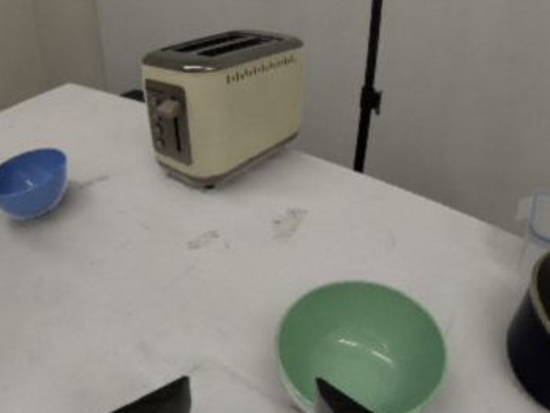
Query: Distance of the blue bowl at [45, 171] from the lens (inches)? No need to be exact. Return JSON.
Result: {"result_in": 21}
Query: What's the depth to the spot at pixel [139, 54] (inches)? No need to be exact. Return JSON.
Result: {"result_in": 60}
Query: the depth at the spot at pixel [179, 402] (inches)? No need to be exact. Return JSON.
Result: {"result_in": 4}
Query: Which of the spot at pixel [15, 230] and the spot at pixel [127, 53] is at the greater distance from the camera? Return JSON.
Result: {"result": "spot at pixel [127, 53]"}
Query: Given the spot at pixel [13, 230] and the spot at pixel [463, 184], return the one farther from the camera. Return JSON.
Result: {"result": "spot at pixel [463, 184]"}
Query: Work out how far the spot at pixel [356, 255] is from the camera's viewpoint. (in inches) No need to be exact. Return JSON.
Result: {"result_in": 17}
